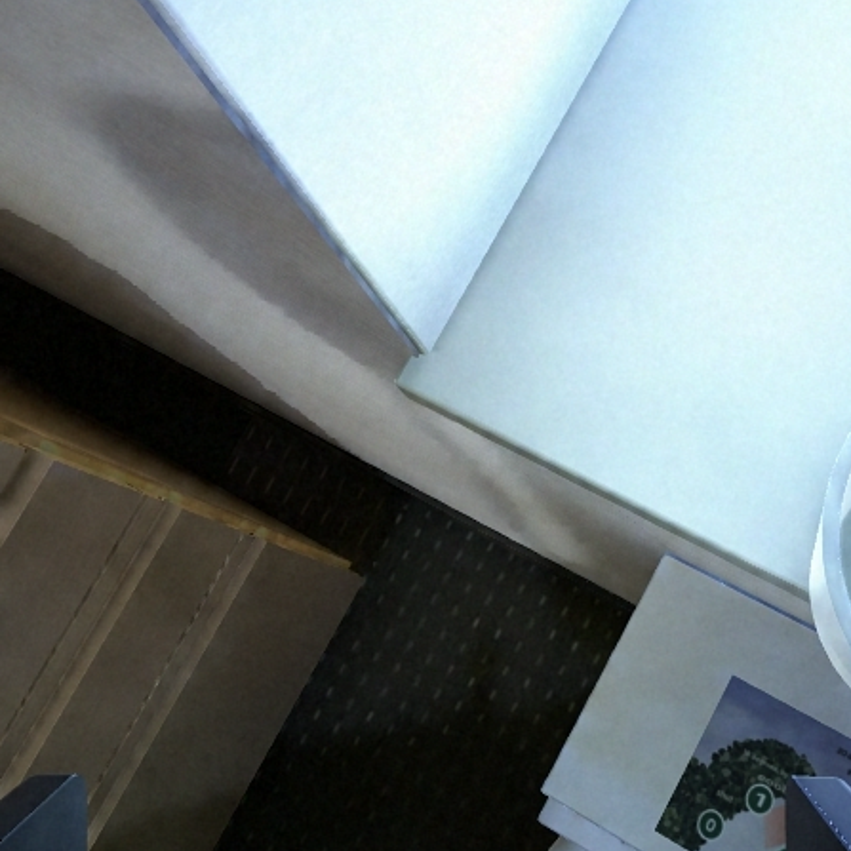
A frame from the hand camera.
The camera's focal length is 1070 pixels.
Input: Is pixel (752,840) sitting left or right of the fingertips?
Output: right
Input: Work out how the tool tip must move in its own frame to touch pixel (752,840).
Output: 11.9 cm to the right, then 12.7 cm down, then 30.6 cm forward
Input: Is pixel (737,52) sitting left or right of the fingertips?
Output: right
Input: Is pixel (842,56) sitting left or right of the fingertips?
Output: right
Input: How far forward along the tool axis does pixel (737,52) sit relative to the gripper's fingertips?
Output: 22.4 cm
